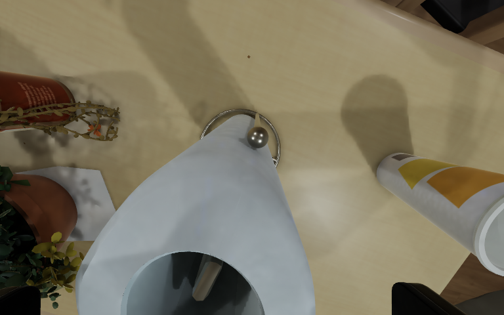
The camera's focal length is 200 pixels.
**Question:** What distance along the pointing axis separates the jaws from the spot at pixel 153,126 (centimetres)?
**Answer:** 26.5 cm

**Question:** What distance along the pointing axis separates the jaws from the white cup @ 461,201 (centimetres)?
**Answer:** 13.3 cm

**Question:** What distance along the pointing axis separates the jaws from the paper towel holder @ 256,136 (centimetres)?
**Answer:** 2.6 cm

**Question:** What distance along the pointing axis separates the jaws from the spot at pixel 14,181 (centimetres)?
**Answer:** 21.4 cm

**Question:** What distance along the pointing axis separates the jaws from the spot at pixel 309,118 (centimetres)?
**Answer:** 25.7 cm

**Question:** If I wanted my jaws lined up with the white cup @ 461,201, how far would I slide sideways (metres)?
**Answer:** Right: 0.209 m

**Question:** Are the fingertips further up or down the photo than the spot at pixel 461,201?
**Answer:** Down

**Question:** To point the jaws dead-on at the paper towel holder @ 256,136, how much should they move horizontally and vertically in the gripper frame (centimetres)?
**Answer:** Right: 1.1 cm and up: 4.9 cm

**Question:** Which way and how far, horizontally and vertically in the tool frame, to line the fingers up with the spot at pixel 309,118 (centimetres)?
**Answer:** Right: 9.9 cm and up: 10.7 cm

